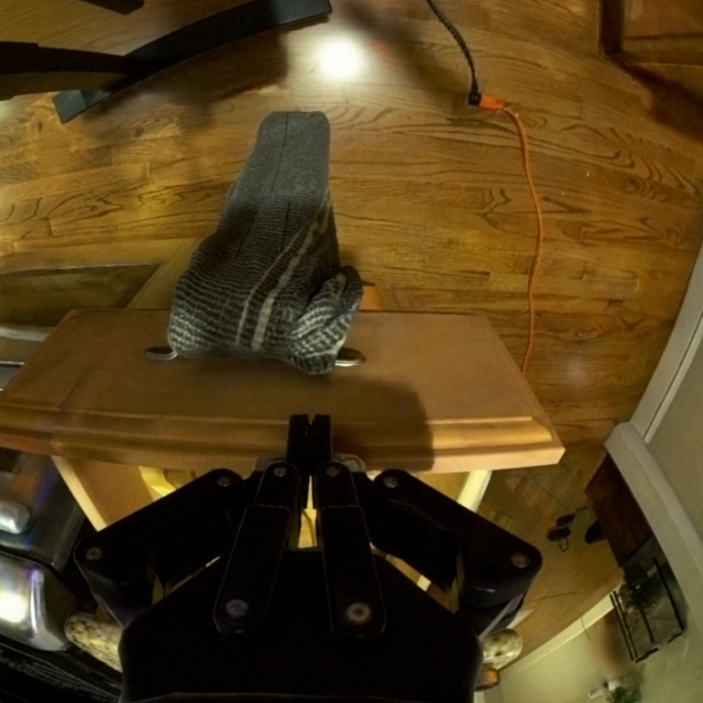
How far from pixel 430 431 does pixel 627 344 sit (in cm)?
152.4

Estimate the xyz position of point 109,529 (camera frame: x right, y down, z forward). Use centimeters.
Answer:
(-6.7, 5.1, 9.4)

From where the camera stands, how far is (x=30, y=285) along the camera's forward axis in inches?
28.12

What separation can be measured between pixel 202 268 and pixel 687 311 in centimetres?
175.2

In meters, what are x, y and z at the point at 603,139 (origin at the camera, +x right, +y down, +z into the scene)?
(0.713, -0.582, 0.895)

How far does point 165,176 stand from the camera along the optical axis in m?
0.882

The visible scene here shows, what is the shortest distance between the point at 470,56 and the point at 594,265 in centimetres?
72.4

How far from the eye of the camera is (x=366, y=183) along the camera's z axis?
3.096 ft

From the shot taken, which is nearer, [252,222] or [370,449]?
[370,449]

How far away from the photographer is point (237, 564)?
85 mm

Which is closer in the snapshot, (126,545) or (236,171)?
(126,545)

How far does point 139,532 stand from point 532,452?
17.3 centimetres

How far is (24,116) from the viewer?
0.715m

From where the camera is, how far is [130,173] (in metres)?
0.864

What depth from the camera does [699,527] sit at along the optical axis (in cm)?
108.2

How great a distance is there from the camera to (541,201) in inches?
39.08

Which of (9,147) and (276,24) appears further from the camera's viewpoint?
(9,147)

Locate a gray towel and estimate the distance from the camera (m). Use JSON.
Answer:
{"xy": [270, 299], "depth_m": 0.197}
